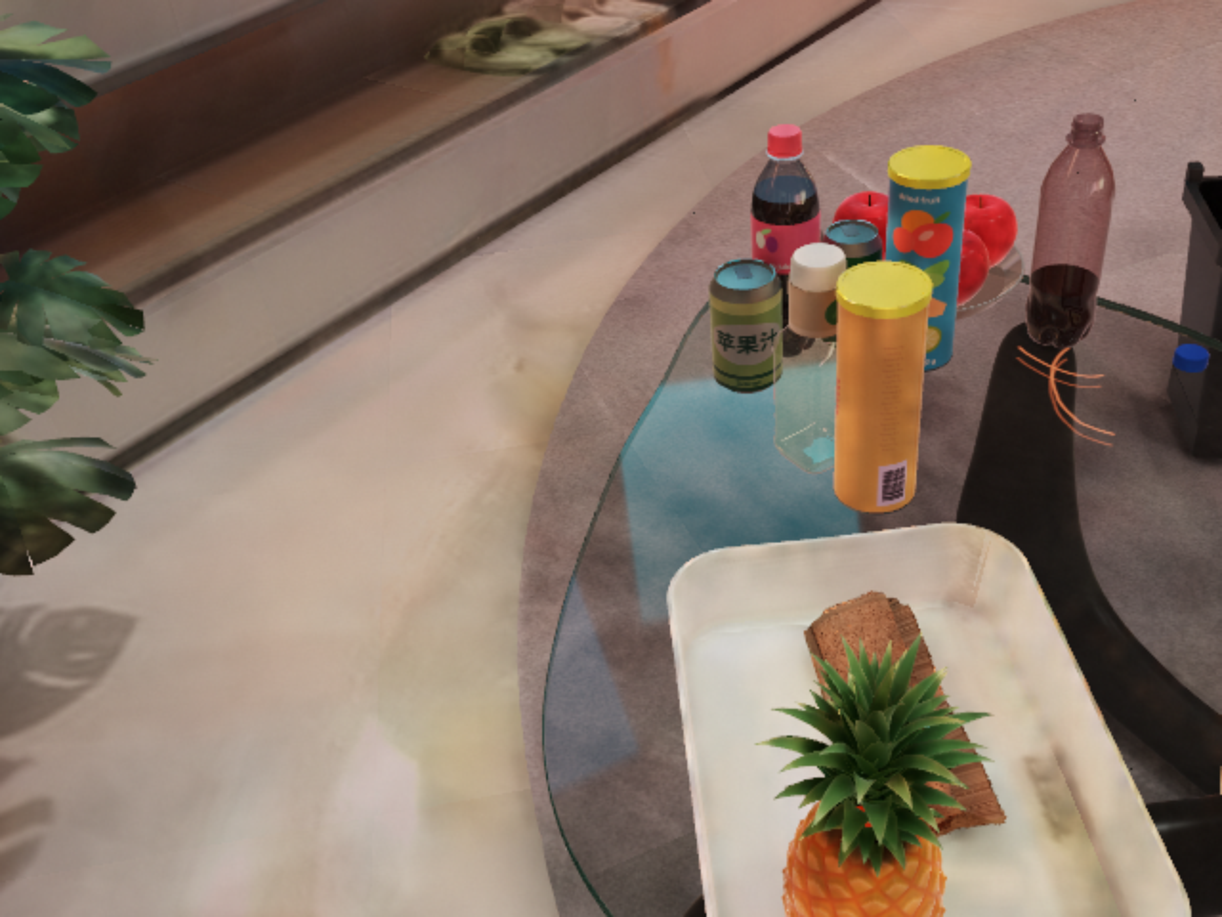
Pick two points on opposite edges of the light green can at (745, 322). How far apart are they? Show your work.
Actual span ~ 12.6 cm
Edge pixels: (743, 257), (749, 393)
Apparent span = sqrt((749 - 743)**2 + (393 - 257)**2) = 136 px
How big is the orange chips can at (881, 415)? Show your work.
Actual span ~ 21.1 cm
Edge pixels: (880, 515), (884, 261)
Apparent span = sqrt((884 - 880)**2 + (515 - 261)**2) = 254 px
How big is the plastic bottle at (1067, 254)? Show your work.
Actual span ~ 21.4 cm
Edge pixels: (1053, 343), (1091, 113)
Apparent span = sqrt((1091 - 1053)**2 + (343 - 113)**2) = 233 px
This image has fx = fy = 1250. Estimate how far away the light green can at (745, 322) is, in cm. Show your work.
Depth = focal length * actual span / apparent span = 1250 * 12.6 / 136 = 115.8 cm
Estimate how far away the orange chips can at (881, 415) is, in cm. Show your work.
Depth = focal length * actual span / apparent span = 1250 * 21.1 / 254 = 103.8 cm
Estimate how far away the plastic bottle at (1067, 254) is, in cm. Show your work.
Depth = focal length * actual span / apparent span = 1250 * 21.4 / 233 = 114.8 cm
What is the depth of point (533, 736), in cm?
137.8
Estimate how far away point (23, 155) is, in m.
0.897
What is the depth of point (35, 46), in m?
0.892
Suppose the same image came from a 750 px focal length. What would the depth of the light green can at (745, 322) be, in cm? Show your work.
Depth = focal length * actual span / apparent span = 750 * 12.6 / 136 = 69.5 cm
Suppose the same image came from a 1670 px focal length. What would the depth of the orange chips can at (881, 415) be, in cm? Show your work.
Depth = focal length * actual span / apparent span = 1670 * 21.1 / 254 = 138.7 cm
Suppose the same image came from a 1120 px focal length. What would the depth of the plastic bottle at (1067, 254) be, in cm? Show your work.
Depth = focal length * actual span / apparent span = 1120 * 21.4 / 233 = 102.9 cm
